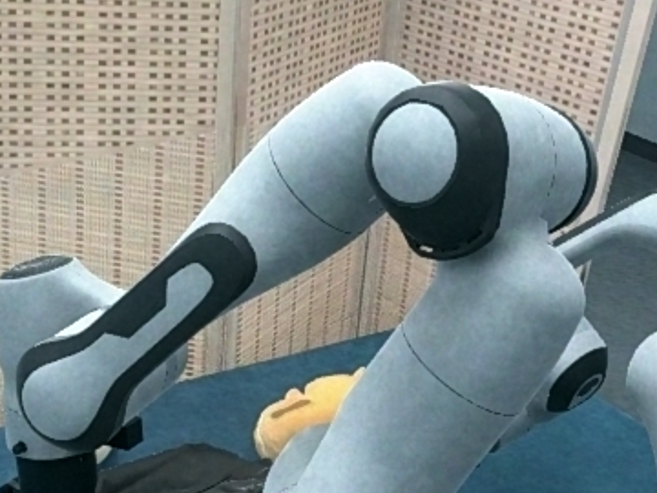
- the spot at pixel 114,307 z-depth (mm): 1048
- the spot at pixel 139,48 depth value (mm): 1866
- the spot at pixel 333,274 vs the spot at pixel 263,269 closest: spot at pixel 263,269
